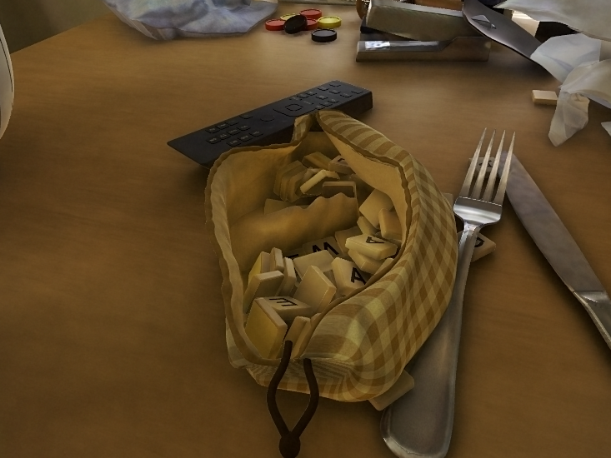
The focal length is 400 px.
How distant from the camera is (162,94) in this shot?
39.9 cm

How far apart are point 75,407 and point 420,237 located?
15.7 centimetres

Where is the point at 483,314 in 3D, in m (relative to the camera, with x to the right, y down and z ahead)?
(0.085, 0.041, 0.192)

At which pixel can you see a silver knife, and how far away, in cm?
[539, 212], 23.6 cm

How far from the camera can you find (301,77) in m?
0.418

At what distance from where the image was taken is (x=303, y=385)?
0.134 m

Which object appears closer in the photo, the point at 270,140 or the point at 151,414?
the point at 151,414

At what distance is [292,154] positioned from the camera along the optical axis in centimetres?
27.2

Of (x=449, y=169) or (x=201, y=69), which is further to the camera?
(x=201, y=69)

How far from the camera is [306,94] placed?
33.8 cm

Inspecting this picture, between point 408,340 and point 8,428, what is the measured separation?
0.162 meters

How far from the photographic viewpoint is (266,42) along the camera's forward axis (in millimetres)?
507

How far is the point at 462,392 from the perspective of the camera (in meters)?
0.164

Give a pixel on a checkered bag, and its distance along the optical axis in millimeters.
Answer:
[373,344], 127 millimeters

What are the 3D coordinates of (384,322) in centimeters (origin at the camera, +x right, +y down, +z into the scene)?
(2.6, 3.1, 13.2)

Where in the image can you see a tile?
(292, 166)

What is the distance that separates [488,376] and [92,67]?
19.82 inches

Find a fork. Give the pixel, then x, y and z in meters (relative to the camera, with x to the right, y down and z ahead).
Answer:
(402, 430), at (0.036, 0.075, 0.149)

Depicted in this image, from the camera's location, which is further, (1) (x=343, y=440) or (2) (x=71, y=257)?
(2) (x=71, y=257)

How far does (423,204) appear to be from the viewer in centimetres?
17.3

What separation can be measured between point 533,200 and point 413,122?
125 mm
